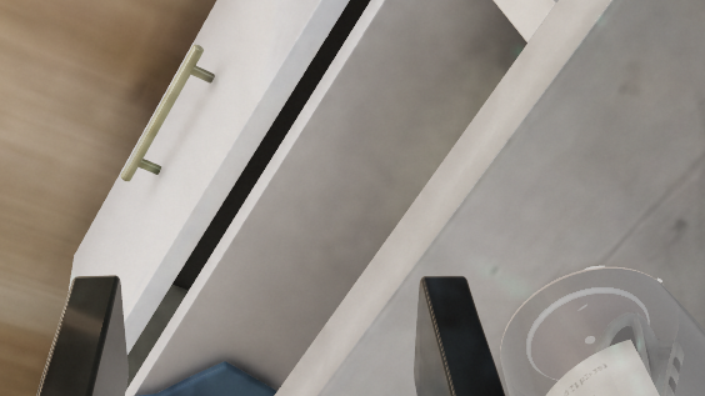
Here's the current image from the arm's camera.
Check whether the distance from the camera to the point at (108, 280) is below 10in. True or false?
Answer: true
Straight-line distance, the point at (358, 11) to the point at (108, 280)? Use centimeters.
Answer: Around 73.2cm.
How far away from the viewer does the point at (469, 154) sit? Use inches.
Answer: 15.9in from the camera.
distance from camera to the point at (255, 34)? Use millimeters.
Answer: Roughly 680mm.
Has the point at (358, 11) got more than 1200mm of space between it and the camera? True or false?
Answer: false
